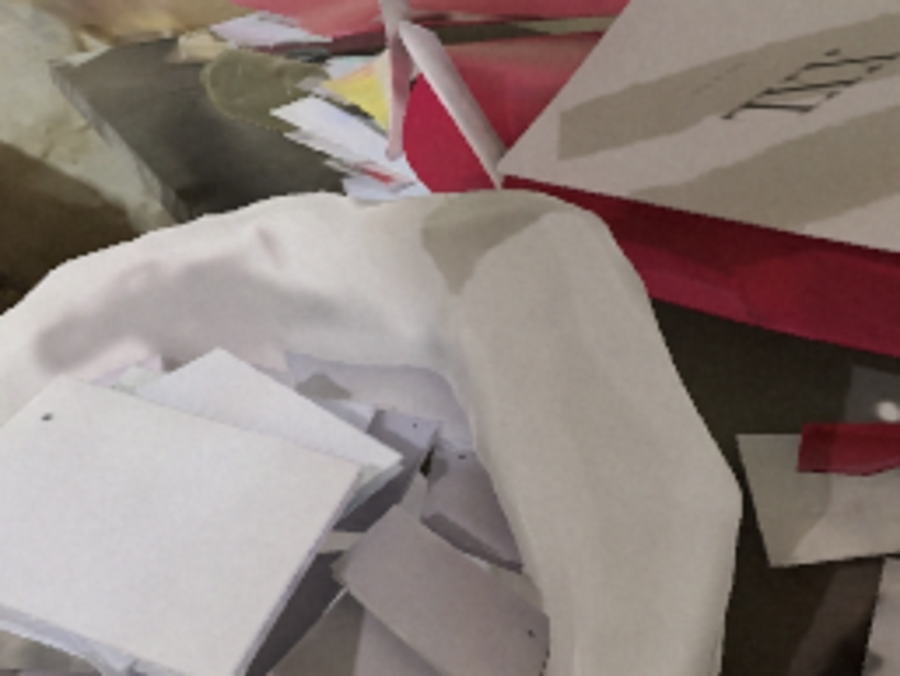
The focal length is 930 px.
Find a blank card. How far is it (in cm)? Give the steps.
Pixel: (509, 649)
Edge pixels: (421, 658), (493, 576)
Span in the image = √((493 - 421)² + (658 - 576)²) = 109 px
Real span ≈ 3.1 cm
Distance from the camera = focal length · real span / span in the image = 930 · 3.1 / 109 = 26.4 cm
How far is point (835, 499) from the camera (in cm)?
27.8
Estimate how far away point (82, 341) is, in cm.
42.1
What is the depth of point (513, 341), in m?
0.273
